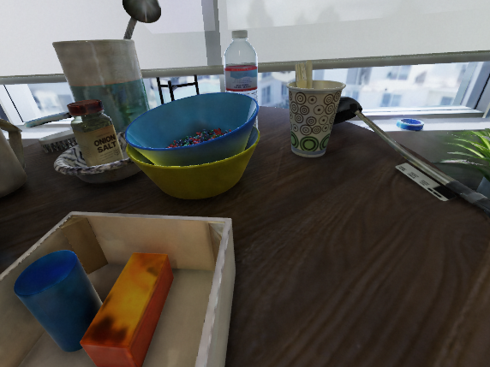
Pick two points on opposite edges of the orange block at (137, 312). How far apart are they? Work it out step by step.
Physical span ≈ 3.9 cm
Edges: (104, 300), (158, 320)
Apparent span = √((158 - 104)² + (320 - 300)²) = 58 px
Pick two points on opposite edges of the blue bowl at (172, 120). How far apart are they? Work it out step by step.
Physical span ≈ 15.4 cm
Edges: (126, 141), (255, 120)
Apparent span = √((255 - 126)² + (141 - 120)²) = 131 px
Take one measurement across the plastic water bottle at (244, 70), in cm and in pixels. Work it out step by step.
Physical span ≈ 6.1 cm
Edges: (224, 70), (257, 70)
Apparent span = 257 - 224 = 33 px
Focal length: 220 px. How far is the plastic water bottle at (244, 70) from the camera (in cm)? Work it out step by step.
Distance from the camera = focal length · physical span / apparent span = 220 · 6.1 / 33 = 40.7 cm
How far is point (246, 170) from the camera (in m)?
0.343
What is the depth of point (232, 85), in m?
0.405
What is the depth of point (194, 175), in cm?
23.4
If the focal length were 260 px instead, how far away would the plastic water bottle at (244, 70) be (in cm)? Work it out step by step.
Distance from the camera = focal length · physical span / apparent span = 260 · 6.1 / 33 = 48.1 cm
